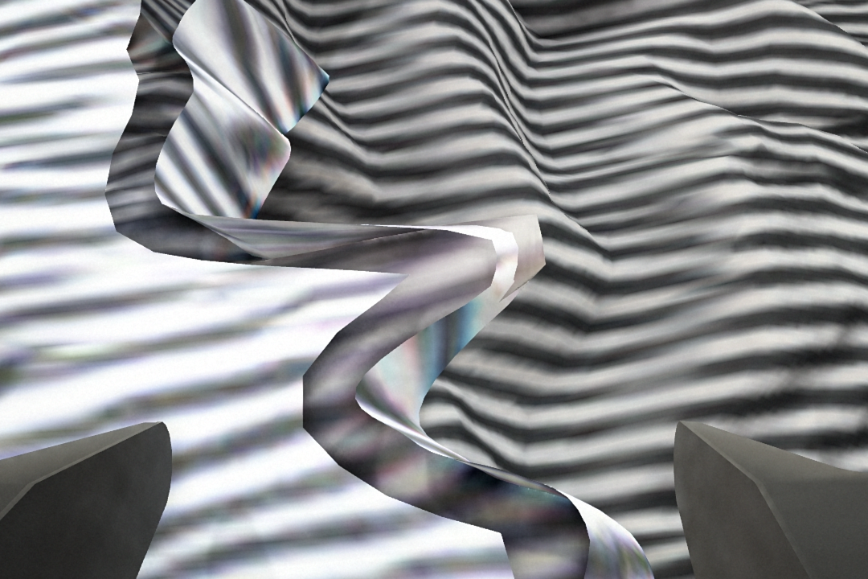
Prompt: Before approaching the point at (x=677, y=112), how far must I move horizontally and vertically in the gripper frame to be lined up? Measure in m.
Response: right 0.040 metres and up 0.023 metres

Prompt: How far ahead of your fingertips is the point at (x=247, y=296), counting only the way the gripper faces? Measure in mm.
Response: 21 millimetres

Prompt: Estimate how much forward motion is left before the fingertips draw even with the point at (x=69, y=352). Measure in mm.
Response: 19 millimetres

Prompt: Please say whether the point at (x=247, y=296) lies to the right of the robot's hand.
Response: no

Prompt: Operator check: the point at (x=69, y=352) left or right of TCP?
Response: left

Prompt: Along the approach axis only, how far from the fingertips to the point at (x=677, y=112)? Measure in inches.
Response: 4.5 inches

